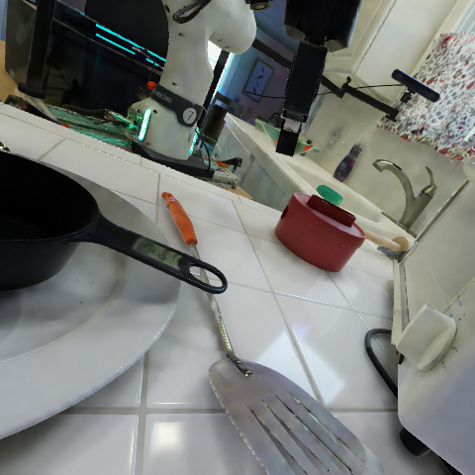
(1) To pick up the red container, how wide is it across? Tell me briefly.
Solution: Just about 4.4in.
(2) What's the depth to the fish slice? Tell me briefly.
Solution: About 6.2in.
